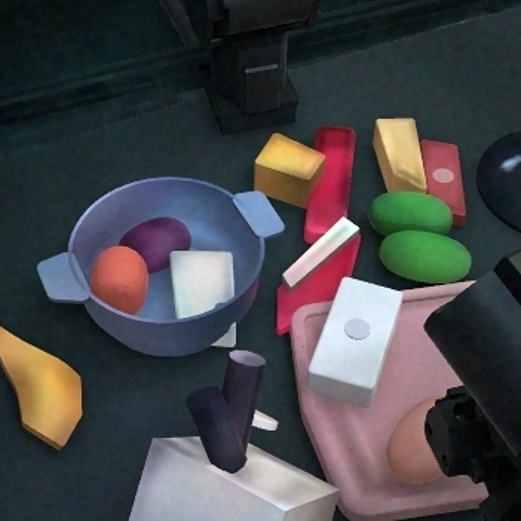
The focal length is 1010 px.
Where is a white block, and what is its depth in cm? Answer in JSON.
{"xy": [359, 361], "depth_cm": 59.4}
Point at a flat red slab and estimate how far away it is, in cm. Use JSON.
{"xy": [315, 267], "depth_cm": 66.9}
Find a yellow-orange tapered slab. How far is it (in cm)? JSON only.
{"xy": [48, 405], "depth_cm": 59.8}
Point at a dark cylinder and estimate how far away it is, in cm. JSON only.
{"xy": [241, 400], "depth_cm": 44.3}
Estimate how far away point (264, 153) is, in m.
0.717
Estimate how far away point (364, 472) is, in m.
0.571
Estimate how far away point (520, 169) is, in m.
0.720
